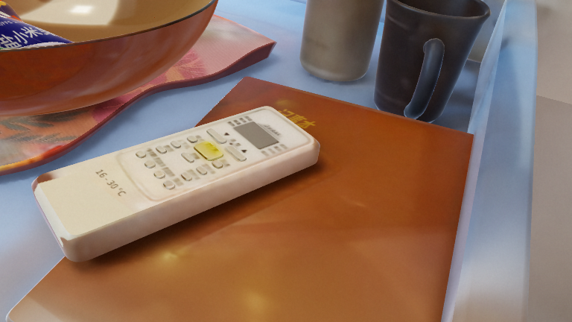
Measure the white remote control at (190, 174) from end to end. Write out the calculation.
Actual span ≈ 14.7 cm
Opposite edges: (46, 223), (310, 135)
Span in pixels = √((310 − 46)² + (223 − 135)²) = 278 px
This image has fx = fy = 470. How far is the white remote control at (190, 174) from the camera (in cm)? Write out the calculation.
Distance from the camera = focal length × actual span / span in pixels = 470 × 14.7 / 278 = 24.9 cm
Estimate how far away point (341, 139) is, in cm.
31.5
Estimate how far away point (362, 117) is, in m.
0.342
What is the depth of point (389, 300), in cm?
21.0
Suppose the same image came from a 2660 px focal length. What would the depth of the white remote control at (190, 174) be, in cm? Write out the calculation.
Distance from the camera = focal length × actual span / span in pixels = 2660 × 14.7 / 278 = 140.7 cm
